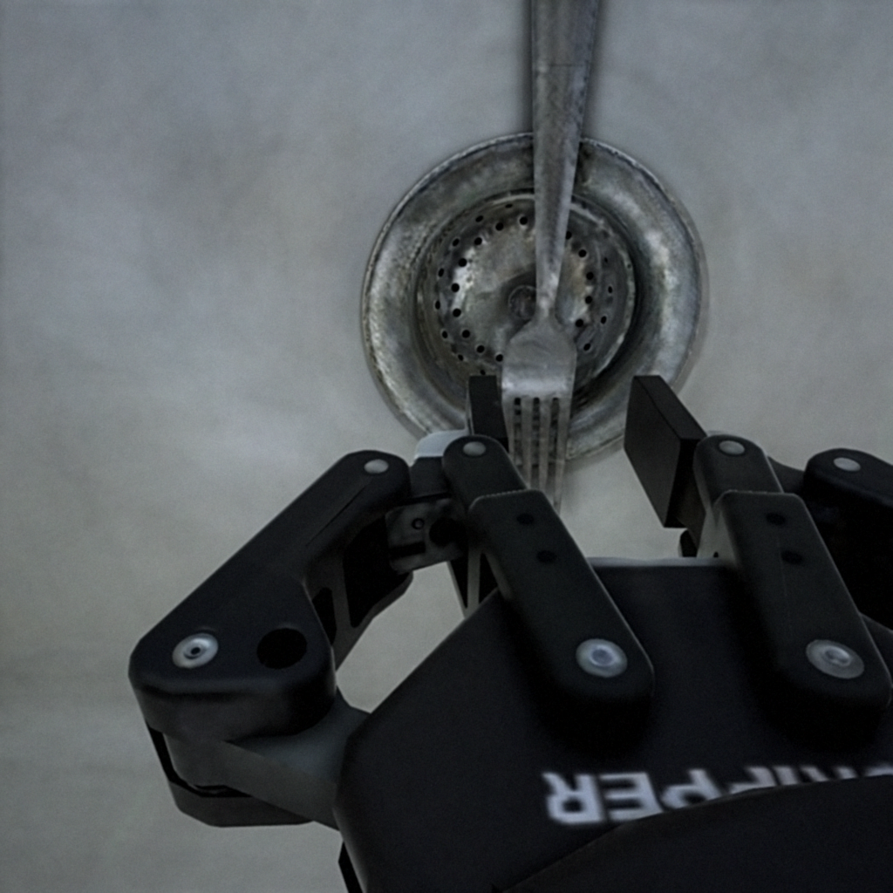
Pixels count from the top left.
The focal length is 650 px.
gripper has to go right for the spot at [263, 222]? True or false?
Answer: false
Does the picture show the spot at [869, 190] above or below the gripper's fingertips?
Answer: The spot at [869, 190] appears above the gripper's fingertips in the picture.
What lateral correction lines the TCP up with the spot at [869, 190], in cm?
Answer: My estimate is 10.3 cm to the right.
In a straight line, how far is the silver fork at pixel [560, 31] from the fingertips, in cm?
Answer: Something like 10.6 cm.
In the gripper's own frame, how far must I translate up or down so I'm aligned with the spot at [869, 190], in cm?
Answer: Go 4.6 cm up.
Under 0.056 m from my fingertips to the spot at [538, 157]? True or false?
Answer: false
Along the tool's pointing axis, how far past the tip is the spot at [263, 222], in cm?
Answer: 6.4 cm.
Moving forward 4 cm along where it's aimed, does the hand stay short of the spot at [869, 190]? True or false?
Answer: true
